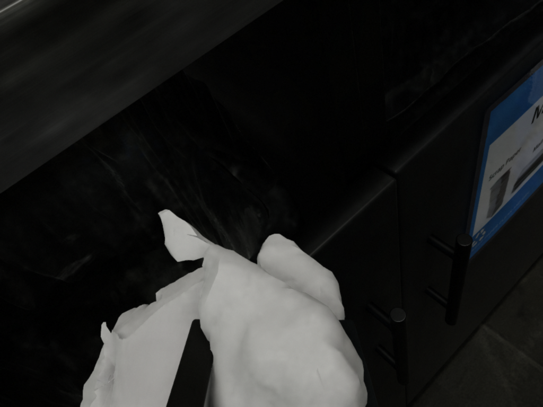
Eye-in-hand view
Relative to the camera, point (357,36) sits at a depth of 21.2 centimetres.
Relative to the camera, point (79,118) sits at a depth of 10.9 centimetres.
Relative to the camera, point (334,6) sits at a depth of 19.2 centimetres.
